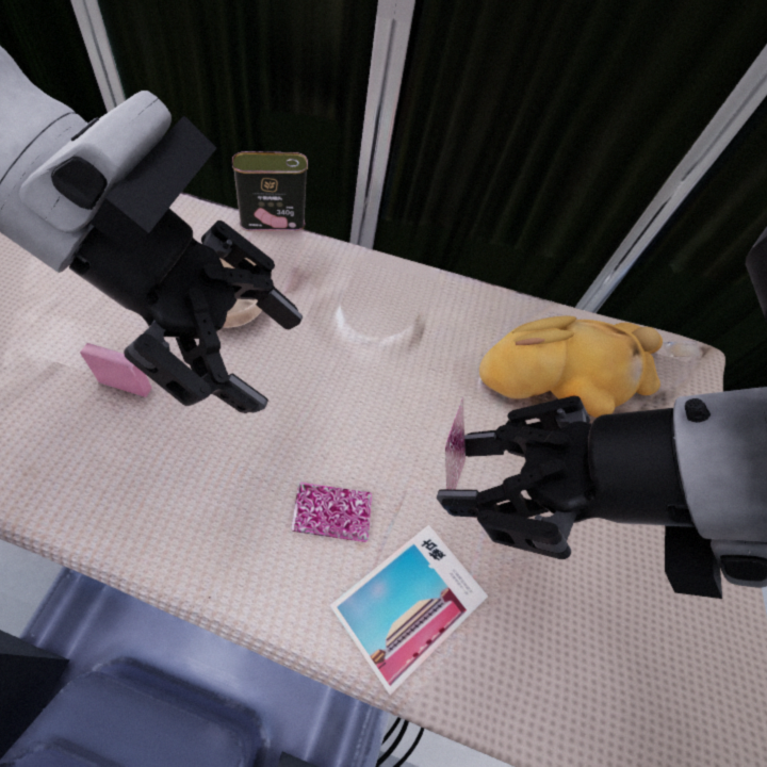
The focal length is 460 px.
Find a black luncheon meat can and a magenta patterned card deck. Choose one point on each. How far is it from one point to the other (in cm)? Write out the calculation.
Black luncheon meat can: pixel (284, 186), depth: about 71.8 cm
Magenta patterned card deck: pixel (313, 508), depth: about 52.4 cm
Offset across the image: about 45.6 cm
Depth offset = 71.8 - 52.4 = 19.4 cm
Straight-line distance = sqrt(offset across the image^2 + depth offset^2) = sqrt(45.6^2 + 19.4^2) = 49.6 cm
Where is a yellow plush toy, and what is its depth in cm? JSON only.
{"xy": [540, 347], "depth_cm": 55.9}
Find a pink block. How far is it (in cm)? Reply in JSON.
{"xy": [103, 362], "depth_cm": 54.8}
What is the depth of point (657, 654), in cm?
46.8
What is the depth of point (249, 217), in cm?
76.1
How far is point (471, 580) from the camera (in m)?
0.49
